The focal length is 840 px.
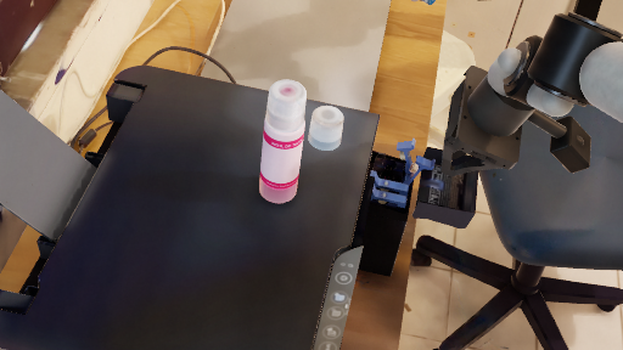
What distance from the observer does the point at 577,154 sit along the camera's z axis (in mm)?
830

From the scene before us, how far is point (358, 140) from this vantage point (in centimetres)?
90.0

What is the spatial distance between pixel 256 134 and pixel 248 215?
0.370 ft

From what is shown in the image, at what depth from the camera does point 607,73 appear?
2.029ft

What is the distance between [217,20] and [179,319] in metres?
0.689

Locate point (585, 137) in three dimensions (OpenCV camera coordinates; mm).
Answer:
(277, -37, 852)

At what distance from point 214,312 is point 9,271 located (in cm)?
34.1

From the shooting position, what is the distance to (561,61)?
659 millimetres

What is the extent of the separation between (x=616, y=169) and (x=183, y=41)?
0.868m

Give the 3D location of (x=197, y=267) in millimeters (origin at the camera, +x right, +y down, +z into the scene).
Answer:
(-103, 84, 765)

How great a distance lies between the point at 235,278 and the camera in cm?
76.1

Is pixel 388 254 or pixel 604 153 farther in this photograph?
pixel 604 153

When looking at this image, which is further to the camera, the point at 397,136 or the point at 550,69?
the point at 397,136

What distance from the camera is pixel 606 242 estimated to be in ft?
4.882

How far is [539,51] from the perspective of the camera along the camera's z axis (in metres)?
0.680

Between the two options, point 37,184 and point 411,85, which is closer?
point 37,184

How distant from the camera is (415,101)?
1226mm

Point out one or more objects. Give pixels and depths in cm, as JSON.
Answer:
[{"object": "pink ink bottle", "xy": [281, 186], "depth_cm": 80.7}]
